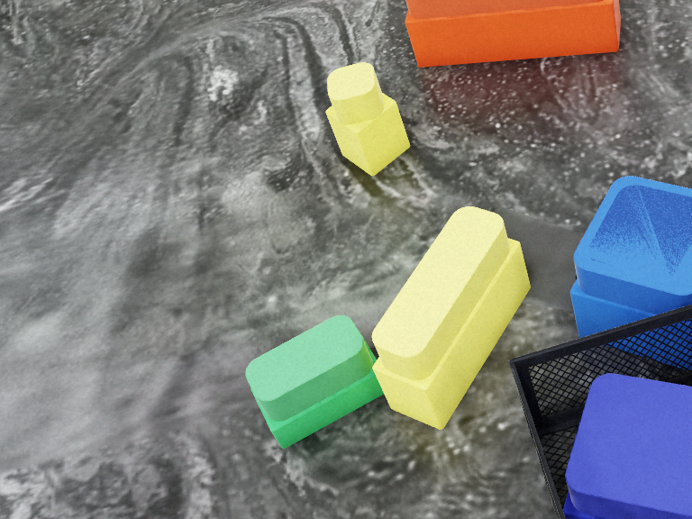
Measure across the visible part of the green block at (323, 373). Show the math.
Physical size ≈ 6.1 cm
Edges: (260, 408), (369, 348)
Size in pixels = sqrt((369 - 260)^2 + (408 - 348)^2) = 124 px
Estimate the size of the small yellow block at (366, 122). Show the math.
Physical size ≈ 6.5 cm
Edges: (344, 66), (384, 166)
Size in pixels = sqrt((384 - 344)^2 + (166 - 66)^2) = 108 px
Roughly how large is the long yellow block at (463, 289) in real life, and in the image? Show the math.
Physical size ≈ 10.7 cm
Edges: (391, 407), (504, 224)
Size in pixels = sqrt((504 - 391)^2 + (407 - 224)^2) = 215 px
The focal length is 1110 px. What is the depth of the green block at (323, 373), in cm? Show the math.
Distance from the camera = focal length * physical size / size in pixels = 1110 * 6.1 / 124 = 54.6 cm
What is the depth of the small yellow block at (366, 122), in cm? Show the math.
Distance from the camera = focal length * physical size / size in pixels = 1110 * 6.5 / 108 = 66.8 cm
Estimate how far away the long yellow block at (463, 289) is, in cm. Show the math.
Distance from the camera = focal length * physical size / size in pixels = 1110 * 10.7 / 215 = 55.2 cm
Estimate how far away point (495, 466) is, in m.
0.526
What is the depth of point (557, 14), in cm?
66.5
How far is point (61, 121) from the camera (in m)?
0.789
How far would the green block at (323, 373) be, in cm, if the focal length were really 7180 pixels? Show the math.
Distance from the camera = focal length * physical size / size in pixels = 7180 * 6.1 / 124 = 353.2 cm
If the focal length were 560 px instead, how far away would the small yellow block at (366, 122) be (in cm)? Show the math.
Distance from the camera = focal length * physical size / size in pixels = 560 * 6.5 / 108 = 33.7 cm
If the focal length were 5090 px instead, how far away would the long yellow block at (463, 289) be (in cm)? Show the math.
Distance from the camera = focal length * physical size / size in pixels = 5090 * 10.7 / 215 = 253.3 cm
